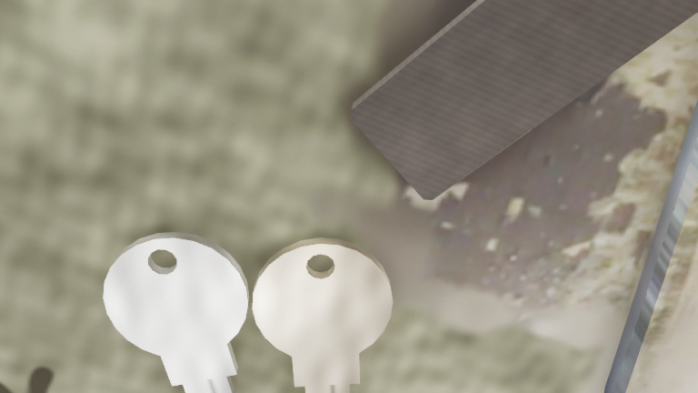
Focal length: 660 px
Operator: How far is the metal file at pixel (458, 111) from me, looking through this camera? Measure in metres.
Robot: That's 0.101 m.
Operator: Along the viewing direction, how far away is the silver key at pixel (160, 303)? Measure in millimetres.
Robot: Estimated at 116 mm.
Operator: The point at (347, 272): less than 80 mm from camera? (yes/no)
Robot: No
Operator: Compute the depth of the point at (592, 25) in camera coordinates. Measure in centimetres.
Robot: Roughly 9.4 cm from the viewpoint.
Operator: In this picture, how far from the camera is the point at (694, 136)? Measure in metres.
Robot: Maybe 0.108 m.
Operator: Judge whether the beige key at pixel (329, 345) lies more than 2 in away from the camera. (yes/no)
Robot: Yes
